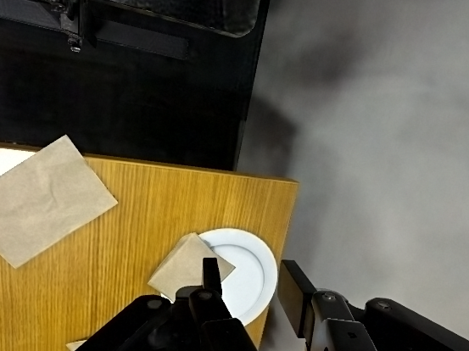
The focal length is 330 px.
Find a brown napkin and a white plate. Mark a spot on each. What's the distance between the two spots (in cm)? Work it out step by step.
Brown napkin: pixel (41, 197), depth ≈ 40.8 cm
White plate: pixel (261, 270), depth ≈ 51.1 cm
Gap across the image ≈ 31.1 cm
Depth gap = 51.1 − 40.8 = 10.3 cm
Total distance = √(gap across the image² + depth gap²) = √(31.1² + 10.3²) = 32.8 cm
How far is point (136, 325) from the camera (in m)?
0.102
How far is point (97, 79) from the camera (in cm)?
106.0
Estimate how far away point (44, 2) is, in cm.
66.3
